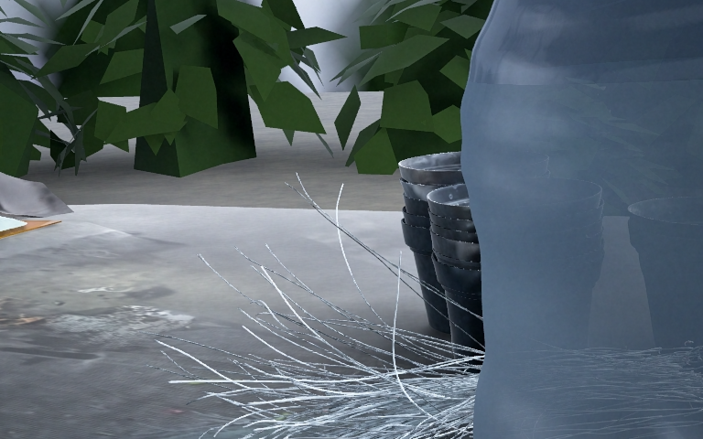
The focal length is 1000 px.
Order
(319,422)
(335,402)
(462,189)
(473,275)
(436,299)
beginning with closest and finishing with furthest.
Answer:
(319,422)
(335,402)
(473,275)
(462,189)
(436,299)

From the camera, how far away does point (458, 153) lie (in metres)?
1.065

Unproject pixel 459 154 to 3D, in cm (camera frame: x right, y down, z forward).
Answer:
(11.6, -7.0, 106.5)

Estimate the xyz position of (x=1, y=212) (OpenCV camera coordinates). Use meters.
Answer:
(-0.703, -0.014, 2.008)

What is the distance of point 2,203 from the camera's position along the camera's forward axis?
80.17 inches

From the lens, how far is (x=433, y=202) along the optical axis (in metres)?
0.832

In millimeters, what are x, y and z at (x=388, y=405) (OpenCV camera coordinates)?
(26, 132, 711)

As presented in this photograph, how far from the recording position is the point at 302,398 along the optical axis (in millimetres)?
613

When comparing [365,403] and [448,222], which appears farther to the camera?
[448,222]

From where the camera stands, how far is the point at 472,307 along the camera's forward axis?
827mm

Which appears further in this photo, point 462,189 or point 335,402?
point 462,189

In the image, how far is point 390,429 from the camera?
26.73 inches

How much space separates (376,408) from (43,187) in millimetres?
1557

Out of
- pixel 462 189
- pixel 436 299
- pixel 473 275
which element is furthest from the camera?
pixel 436 299

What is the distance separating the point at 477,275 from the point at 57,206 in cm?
140.8

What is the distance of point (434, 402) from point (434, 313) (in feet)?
1.013

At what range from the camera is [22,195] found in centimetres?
206.9

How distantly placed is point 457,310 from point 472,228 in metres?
0.083

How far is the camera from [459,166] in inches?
41.79

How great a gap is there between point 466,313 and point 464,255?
5.5cm

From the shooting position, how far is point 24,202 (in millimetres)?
2055

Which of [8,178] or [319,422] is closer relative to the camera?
[319,422]

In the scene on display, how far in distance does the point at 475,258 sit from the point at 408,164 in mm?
247
